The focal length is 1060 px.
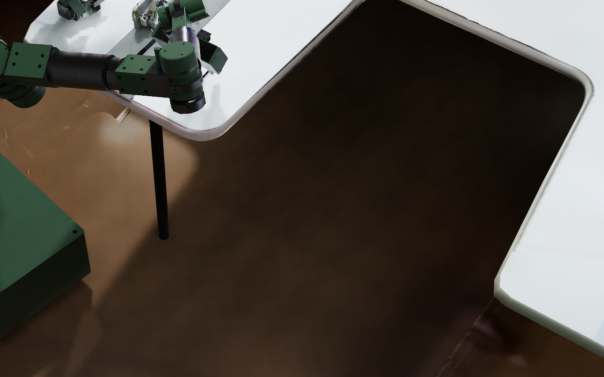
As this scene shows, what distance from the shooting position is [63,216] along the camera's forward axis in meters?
2.824

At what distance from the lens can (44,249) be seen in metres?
2.757

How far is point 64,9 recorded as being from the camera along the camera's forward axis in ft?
8.150

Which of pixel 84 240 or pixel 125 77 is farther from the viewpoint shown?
pixel 84 240

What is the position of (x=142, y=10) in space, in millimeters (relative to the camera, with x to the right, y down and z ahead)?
(-377, -423, 2506)

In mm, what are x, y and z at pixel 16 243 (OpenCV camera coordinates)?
(-745, 144, 2763)

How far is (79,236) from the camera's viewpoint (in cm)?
278.9

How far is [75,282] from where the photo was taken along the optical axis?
9.556 ft

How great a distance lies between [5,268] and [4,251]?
5.3 cm

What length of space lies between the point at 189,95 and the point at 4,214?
1.163 m

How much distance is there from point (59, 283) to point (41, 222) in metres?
0.177

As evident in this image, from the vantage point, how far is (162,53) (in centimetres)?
181.7

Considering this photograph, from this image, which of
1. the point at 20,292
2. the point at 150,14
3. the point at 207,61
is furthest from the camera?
the point at 20,292

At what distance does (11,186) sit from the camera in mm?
2875

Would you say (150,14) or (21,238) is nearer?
(150,14)

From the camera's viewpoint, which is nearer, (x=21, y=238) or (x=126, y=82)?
(x=126, y=82)

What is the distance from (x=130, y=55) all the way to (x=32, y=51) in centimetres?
18.5

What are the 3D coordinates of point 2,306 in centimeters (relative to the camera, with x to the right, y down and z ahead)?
(-76.9, 30.2, 271.2)

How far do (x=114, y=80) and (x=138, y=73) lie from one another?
0.180ft

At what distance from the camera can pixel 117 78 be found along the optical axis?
6.125 ft

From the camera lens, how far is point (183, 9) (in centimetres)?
211.1

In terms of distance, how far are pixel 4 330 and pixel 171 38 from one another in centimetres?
114.9

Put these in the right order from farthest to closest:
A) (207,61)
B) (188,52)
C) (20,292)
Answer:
(20,292), (207,61), (188,52)
